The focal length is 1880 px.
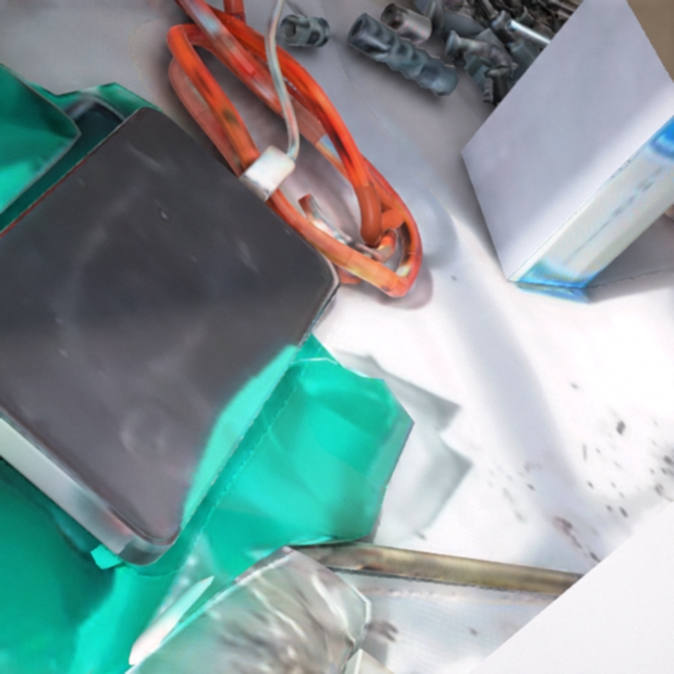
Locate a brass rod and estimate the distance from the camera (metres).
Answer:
(512, 577), 0.510 metres

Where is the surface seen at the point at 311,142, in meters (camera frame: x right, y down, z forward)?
(-0.008, -0.061, 0.590)

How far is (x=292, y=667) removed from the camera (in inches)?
16.93

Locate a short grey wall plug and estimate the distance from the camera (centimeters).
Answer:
[315,27], 63.3 centimeters

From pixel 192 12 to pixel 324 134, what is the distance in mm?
57

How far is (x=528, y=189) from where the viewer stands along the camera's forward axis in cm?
62.1

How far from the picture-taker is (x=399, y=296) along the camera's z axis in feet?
1.863

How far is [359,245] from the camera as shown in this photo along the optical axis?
0.557 m

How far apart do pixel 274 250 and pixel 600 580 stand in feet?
1.449

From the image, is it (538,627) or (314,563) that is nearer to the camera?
(538,627)

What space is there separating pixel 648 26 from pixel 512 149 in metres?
0.066

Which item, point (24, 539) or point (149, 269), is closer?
point (24, 539)

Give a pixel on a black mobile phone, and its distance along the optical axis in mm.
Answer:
(201, 279), 486 mm

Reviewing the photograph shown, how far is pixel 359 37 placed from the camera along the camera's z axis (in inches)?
25.65

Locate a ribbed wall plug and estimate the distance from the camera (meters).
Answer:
(438, 80), 0.664 meters

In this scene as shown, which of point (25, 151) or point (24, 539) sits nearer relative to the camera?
point (24, 539)

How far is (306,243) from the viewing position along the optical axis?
0.535 metres

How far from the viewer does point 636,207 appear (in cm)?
61.3

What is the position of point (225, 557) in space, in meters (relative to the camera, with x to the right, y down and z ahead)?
(-0.026, 0.051, 0.439)

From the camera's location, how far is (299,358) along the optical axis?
1.712ft
